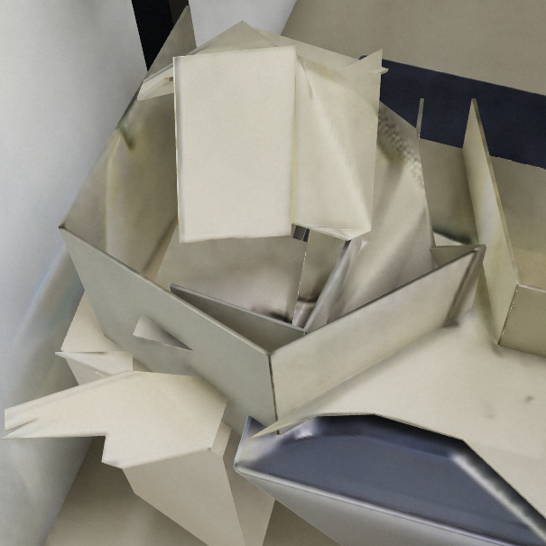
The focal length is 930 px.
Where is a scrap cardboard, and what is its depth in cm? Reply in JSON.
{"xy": [206, 108], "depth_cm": 56.3}
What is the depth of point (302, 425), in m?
0.687
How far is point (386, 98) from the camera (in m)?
0.856
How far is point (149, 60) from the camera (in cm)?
83.8
